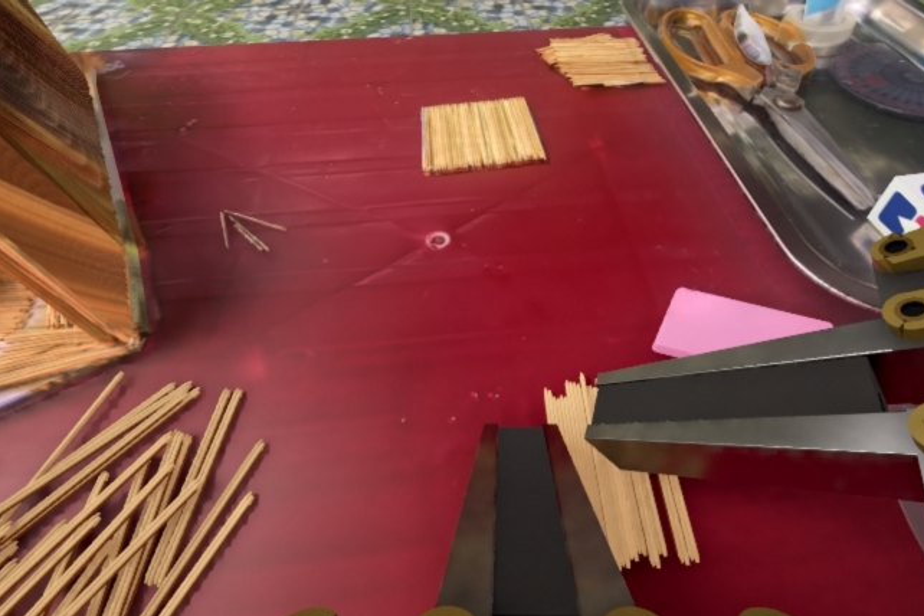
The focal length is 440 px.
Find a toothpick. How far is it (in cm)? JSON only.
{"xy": [45, 600], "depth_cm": 11.6}
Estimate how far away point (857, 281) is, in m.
0.159
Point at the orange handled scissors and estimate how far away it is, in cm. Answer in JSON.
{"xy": [785, 87], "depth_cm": 26.2}
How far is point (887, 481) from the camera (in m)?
0.088
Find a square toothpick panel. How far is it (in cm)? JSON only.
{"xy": [498, 123], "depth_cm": 25.7}
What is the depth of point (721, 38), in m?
0.295
